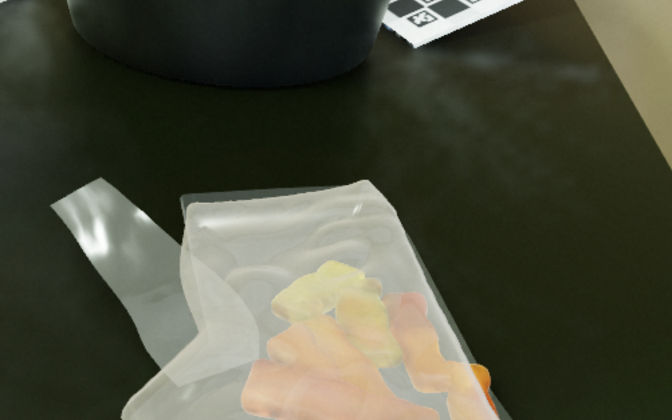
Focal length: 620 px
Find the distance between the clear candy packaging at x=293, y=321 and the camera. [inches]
Approx. 5.9 inches

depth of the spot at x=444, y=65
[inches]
Approx. 13.9 inches

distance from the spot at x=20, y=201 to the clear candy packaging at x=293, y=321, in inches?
Approx. 4.5 inches

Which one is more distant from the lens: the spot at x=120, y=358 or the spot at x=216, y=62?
The spot at x=216, y=62

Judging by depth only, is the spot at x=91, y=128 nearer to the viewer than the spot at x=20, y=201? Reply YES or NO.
NO

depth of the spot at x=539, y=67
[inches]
Approx. 14.6 inches

